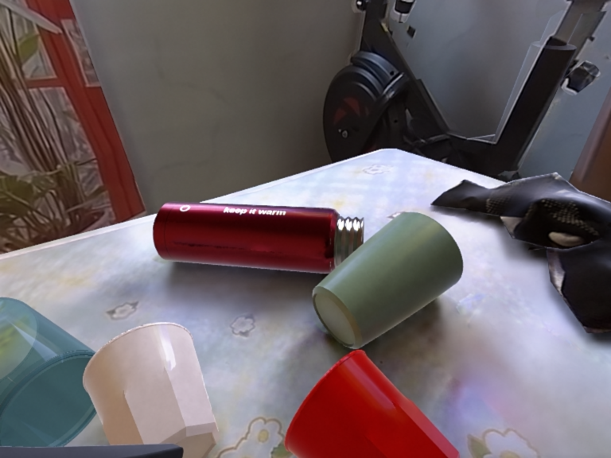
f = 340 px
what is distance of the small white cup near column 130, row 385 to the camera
around 180 millimeters
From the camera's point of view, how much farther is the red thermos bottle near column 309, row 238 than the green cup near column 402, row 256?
around 51 millimeters
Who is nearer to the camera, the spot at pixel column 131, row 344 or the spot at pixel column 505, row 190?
the spot at pixel column 131, row 344
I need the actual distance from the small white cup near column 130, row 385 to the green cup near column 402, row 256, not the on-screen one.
around 185 millimeters
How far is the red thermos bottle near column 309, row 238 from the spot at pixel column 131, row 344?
around 155 millimeters
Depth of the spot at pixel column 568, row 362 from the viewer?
around 234 millimeters
